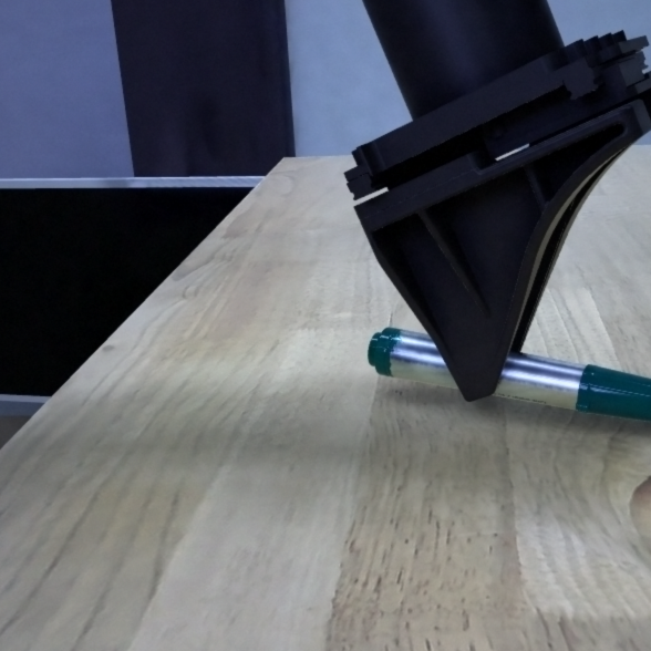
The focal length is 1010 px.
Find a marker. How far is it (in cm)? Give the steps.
Pixel: (565, 379)
Opposite edges: (534, 402), (543, 356)
Apparent size = sqrt((543 - 534)^2 + (402 - 356)^2) = 47 px
True size ≈ 1.8 cm
Depth = focal length * true size / apparent size = 1010 * 1.8 / 47 = 38.7 cm
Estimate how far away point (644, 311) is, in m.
0.491
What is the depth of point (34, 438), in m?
0.385
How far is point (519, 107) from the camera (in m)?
0.323
